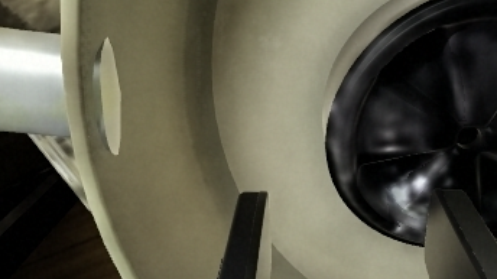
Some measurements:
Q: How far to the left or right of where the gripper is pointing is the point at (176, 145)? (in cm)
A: left by 5.3 cm
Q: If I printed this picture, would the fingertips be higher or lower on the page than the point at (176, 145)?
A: lower
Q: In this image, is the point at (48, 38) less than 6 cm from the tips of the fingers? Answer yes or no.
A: no
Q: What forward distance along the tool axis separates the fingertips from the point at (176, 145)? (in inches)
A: 1.6 in
